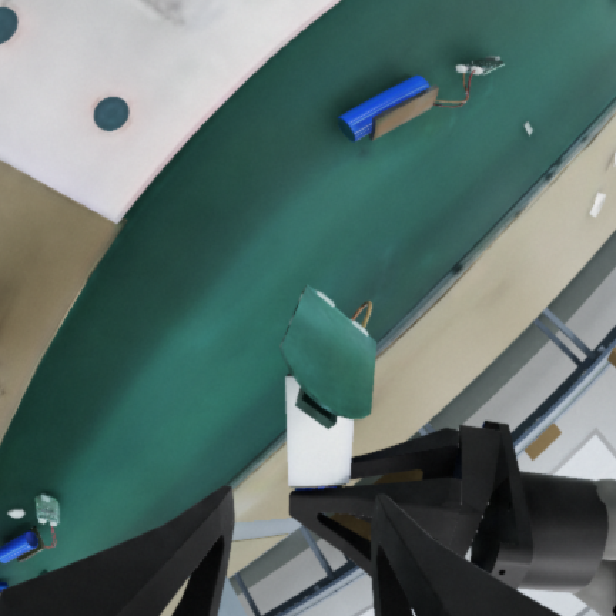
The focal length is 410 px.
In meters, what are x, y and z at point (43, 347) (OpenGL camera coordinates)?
(-0.172, -0.020, -0.227)

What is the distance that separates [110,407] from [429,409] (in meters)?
0.55

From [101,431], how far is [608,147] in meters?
0.70

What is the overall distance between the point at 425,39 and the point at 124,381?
0.34 m

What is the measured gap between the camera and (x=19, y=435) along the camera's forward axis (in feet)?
0.88

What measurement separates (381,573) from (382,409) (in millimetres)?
495

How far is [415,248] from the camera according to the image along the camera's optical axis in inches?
15.28

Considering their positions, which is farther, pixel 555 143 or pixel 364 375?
pixel 555 143

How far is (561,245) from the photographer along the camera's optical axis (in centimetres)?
54.2

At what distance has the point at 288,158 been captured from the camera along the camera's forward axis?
0.26 meters

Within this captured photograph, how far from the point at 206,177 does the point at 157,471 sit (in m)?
0.32

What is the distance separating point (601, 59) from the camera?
33.1 cm

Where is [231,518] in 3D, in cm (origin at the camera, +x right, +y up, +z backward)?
(-2.2, -6.0, -10.4)

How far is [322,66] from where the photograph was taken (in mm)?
224

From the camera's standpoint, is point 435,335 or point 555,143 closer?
point 555,143

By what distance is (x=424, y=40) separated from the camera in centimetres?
24.0

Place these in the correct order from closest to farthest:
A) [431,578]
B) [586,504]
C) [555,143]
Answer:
[431,578]
[586,504]
[555,143]

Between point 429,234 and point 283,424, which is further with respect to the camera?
point 283,424

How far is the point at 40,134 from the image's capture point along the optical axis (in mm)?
156

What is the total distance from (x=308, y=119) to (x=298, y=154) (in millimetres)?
25

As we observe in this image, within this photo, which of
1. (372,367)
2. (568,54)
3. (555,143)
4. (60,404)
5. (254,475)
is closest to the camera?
(372,367)

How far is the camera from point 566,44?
0.30 m

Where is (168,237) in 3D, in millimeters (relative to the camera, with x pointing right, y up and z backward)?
(-88, 47, -249)
